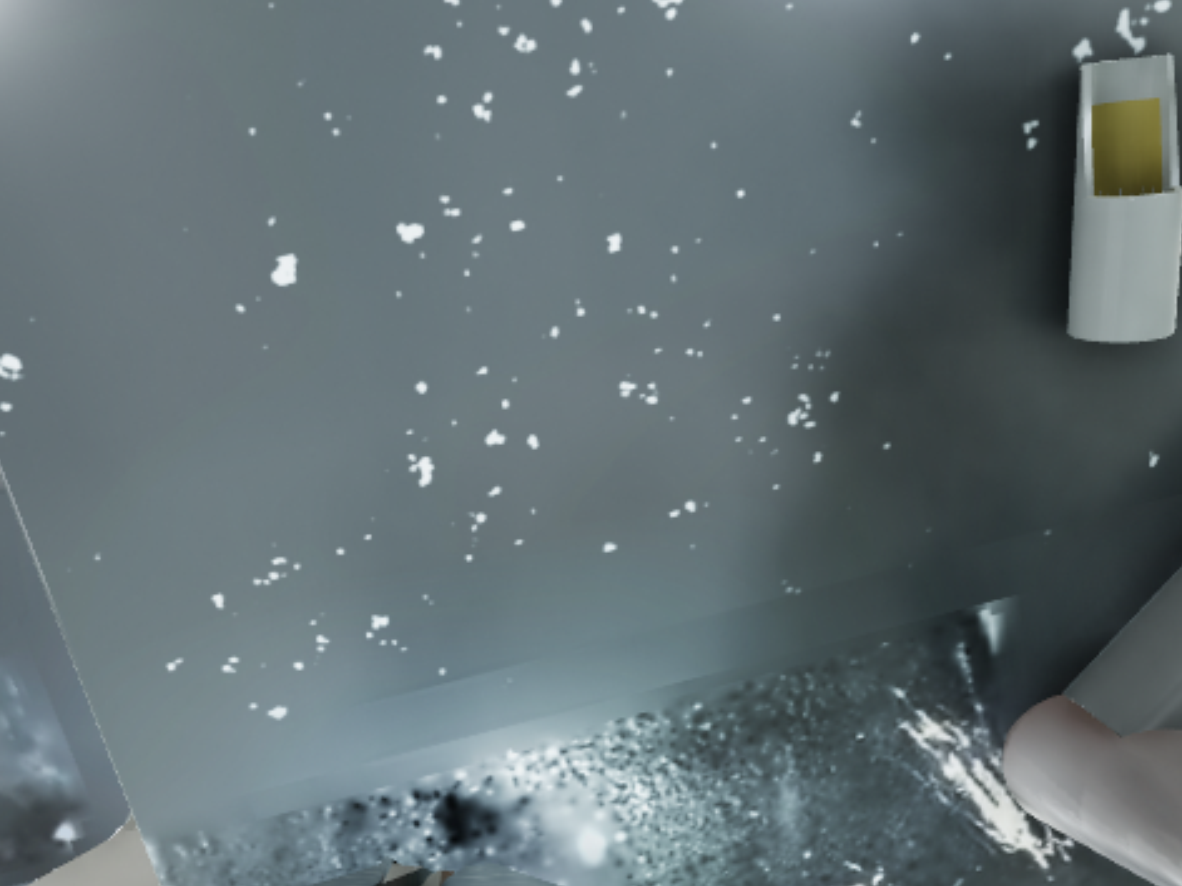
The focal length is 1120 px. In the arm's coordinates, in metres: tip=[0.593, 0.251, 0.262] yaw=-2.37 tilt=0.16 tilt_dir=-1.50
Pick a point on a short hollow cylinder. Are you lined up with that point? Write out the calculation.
Short hollow cylinder: at (1110, 126)
Where the gripper would land: (390, 367)
Error right in the image ≈ 0.159 m
Error up in the image ≈ 0.052 m
Image right, in the arm's axes = (cos(yaw), sin(yaw)) = (cos(-2.37), sin(-2.37)) = (-0.717, -0.697)
Image up, in the arm's axes = (-sin(yaw), cos(yaw)) = (0.697, -0.717)
Move = error right × image right + error up × image up = 0.159 × (-0.717, -0.697) + 0.052 × (0.697, -0.717) = (-0.078, -0.148) m
Goal = tip + move = (0.593, 0.251) + (-0.078, -0.148) = (0.515, 0.103) m
Distance to move = √((-0.078)² + (-0.148)²) = 0.167 m
Lined up (within 0.02 m)? 0.167 ≥ 0.02, so no
